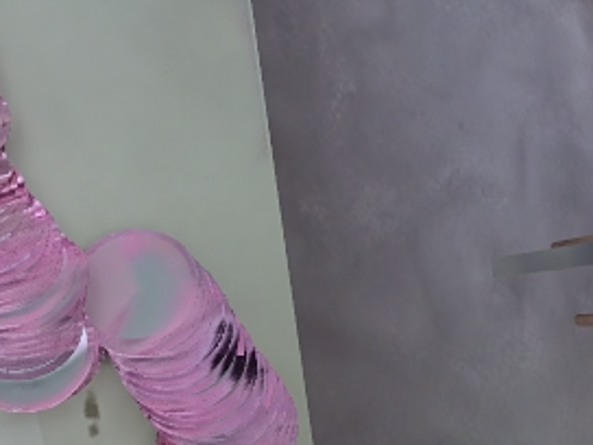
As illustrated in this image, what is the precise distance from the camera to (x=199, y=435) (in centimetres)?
67.1

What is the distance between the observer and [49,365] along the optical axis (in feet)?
1.996

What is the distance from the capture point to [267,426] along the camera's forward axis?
0.707 m

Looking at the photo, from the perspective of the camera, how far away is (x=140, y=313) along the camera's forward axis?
0.688 meters

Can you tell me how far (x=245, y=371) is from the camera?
715 millimetres

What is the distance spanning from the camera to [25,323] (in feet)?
1.936

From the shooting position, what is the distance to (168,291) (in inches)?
27.84

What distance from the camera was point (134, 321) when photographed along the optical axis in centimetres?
68.1

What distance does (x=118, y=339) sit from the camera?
667 mm
